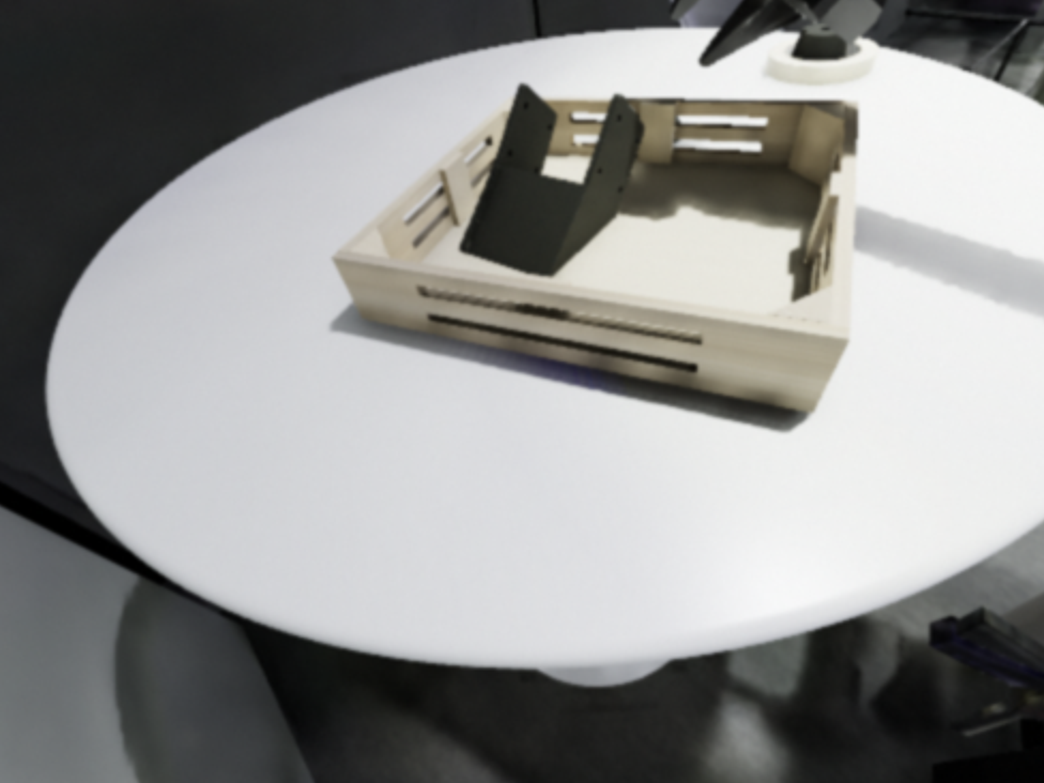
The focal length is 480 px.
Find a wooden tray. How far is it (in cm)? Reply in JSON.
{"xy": [704, 262], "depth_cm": 34.2}
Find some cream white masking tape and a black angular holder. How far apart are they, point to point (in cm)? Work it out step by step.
Cream white masking tape: pixel (803, 71), depth ≈ 52.2 cm
Black angular holder: pixel (529, 217), depth ≈ 36.2 cm
Difference in the image plane ≈ 36.8 cm
Depth difference = 52.2 − 36.2 = 16.0 cm
Straight-line distance = √(difference in the image plane² + depth difference²) = √(36.8² + 16.0²) = 40.1 cm
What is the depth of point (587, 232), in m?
0.367
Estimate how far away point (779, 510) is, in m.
0.219
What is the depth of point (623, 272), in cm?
34.5
